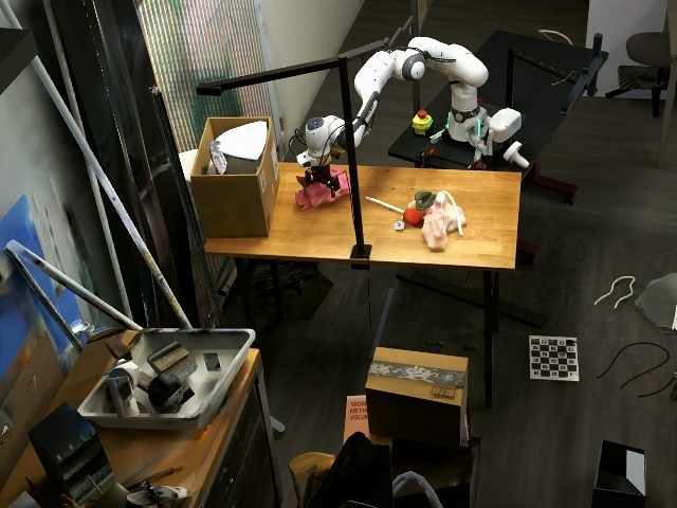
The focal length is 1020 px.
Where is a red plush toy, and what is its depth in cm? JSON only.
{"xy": [413, 221], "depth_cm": 399.5}
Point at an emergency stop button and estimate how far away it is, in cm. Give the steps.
Location: (422, 129)
Endpoints: (423, 110), (423, 137)
Apparent size = 137 - 110 = 27 px
Actual size ≈ 12.0 cm
Distance = focal length * actual size / apparent size = 1020 * 12.0 / 27 = 453.3 cm
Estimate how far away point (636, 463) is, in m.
3.91
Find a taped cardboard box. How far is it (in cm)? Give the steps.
Location: (412, 400)
Endpoints: (365, 391), (466, 404)
Apparent size = sqrt((466 - 365)^2 + (404 - 391)^2) = 102 px
Actual size ≈ 35.1 cm
Distance = focal length * actual size / apparent size = 1020 * 35.1 / 102 = 351.0 cm
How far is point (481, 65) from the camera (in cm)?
416.9
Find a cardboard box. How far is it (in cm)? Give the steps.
Location: (249, 207)
Endpoints: (235, 117), (235, 238)
Apparent size = 238 - 117 = 121 px
Actual size ≈ 50.2 cm
Distance = focal length * actual size / apparent size = 1020 * 50.2 / 121 = 423.2 cm
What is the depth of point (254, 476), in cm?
361.3
